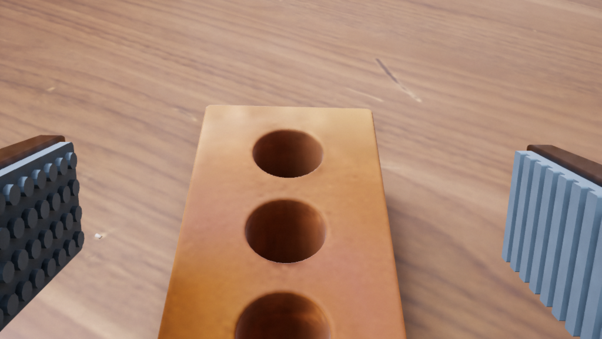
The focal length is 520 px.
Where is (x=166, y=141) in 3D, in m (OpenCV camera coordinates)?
(-0.055, -0.011, 0.212)

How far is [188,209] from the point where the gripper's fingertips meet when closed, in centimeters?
3.6

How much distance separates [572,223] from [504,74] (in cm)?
19.3

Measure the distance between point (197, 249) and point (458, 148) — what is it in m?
0.129

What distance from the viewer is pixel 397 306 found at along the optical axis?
0.383 ft

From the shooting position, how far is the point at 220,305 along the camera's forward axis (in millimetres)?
116

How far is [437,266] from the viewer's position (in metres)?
0.173

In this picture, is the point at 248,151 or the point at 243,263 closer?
the point at 243,263

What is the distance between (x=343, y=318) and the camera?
0.375ft

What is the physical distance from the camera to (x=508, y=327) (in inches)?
6.21

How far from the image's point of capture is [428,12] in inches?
11.61

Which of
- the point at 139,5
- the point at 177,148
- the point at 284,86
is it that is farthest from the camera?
the point at 139,5

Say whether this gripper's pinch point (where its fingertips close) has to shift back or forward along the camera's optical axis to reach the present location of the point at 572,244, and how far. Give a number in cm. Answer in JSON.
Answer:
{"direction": "back", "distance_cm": 3.6}

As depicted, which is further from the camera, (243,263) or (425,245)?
(425,245)

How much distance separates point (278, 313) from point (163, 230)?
0.070 m

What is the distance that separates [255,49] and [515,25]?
0.146m

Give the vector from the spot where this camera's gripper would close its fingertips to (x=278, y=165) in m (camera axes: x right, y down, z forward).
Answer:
(-0.006, -0.004, 0.056)

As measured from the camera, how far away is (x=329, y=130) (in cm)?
15.9

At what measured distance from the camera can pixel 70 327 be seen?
0.504 ft

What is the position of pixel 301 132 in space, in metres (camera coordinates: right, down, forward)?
(0.000, -0.011, 0.159)

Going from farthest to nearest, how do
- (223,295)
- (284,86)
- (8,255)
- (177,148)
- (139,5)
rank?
(139,5) → (284,86) → (177,148) → (223,295) → (8,255)

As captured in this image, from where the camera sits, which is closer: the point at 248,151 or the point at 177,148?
the point at 248,151

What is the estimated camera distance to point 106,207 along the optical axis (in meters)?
0.187

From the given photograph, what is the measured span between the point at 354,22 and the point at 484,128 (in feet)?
0.328

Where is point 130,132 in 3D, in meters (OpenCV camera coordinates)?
(-0.071, -0.015, 0.215)

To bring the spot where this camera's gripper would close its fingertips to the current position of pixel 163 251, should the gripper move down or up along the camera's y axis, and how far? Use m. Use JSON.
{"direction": "down", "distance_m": 0.025}
